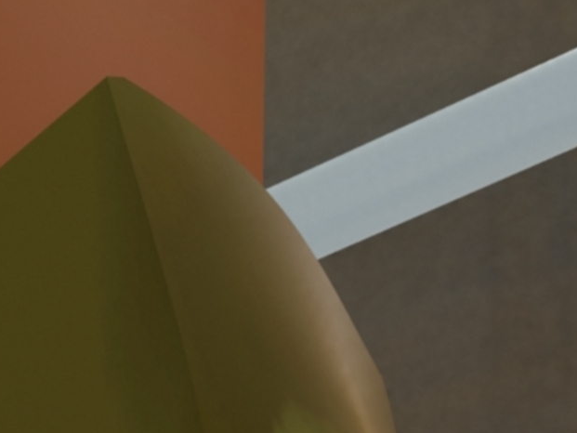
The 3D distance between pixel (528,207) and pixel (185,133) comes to 683 millimetres.
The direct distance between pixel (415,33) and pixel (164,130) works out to 740 millimetres.
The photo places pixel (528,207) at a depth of 1074 millimetres.
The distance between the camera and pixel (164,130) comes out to 391 millimetres.
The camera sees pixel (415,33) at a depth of 1127 millimetres.
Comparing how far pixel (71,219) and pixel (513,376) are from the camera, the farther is pixel (513,376).
